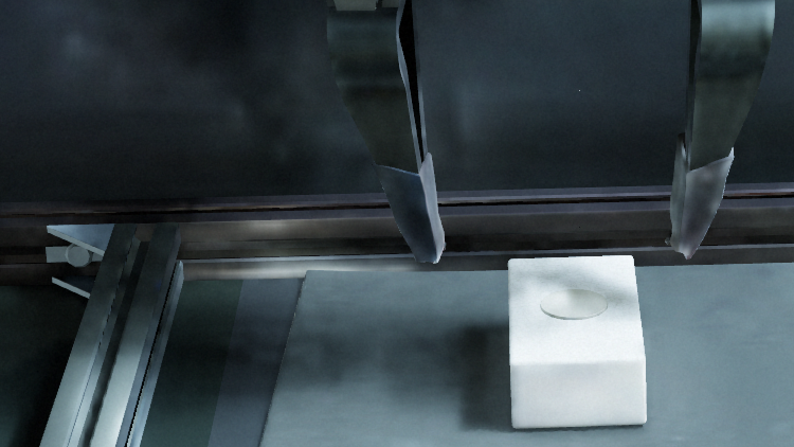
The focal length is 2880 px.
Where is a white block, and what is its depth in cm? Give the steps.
Position in the image: (598, 335)
Edge pixels: (509, 344), (642, 339)
Apparent size = √((642 - 509)² + (344 - 339)²) = 133 px
Actual size ≈ 3.6 cm
Depth = focal length · actual size / apparent size = 2880 · 3.6 / 133 = 78.0 cm
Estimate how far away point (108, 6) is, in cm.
86.5
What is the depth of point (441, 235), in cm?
79.1
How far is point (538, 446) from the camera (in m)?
0.770
